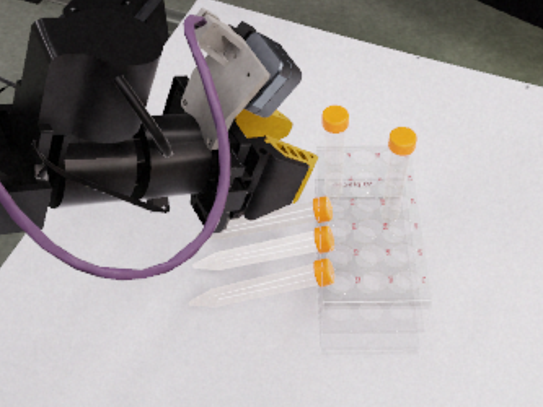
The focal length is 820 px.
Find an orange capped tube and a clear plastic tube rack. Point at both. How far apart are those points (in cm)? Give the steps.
Orange capped tube: at (294, 282), depth ≈ 62.7 cm
Clear plastic tube rack: at (375, 259), depth ≈ 68.3 cm
Difference in the image plane ≈ 6.9 cm
Depth difference = 68.3 - 62.7 = 5.6 cm
Straight-line distance = √(difference in the image plane² + depth difference²) = √(6.9² + 5.6²) = 8.9 cm
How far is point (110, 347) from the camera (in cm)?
63.3
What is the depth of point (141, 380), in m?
0.62
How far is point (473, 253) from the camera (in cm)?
69.3
